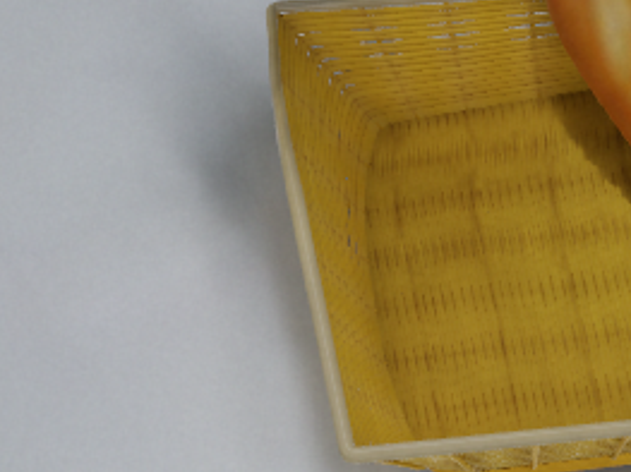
Distance of the baguette at pixel 613,15 from the lens? Tell me briefly. 2.34 m.
From where this photo was taken, how far away is the surface at 433,85? Tell me briefly. Close to 2.41 m.
Quick one: depth of the surface at 80,82? Tell me briefly. Roughly 2.47 m from the viewpoint.
Could you estimate how far the surface at 521,410 is from the camera? Tell me briefly. Looks like 2.28 m.
The surface at 164,451 is how far from the camera? Tell me briefly. Close to 2.29 m.
Please tell me the depth of the surface at 221,310 as seen from the camera. Tell me briefly. Roughly 2.35 m from the viewpoint.
If you measured straight from the baguette at pixel 613,15 to the surface at 164,451 with a ruler, what would you get? Tell me briefly. Roughly 0.34 m in a straight line.
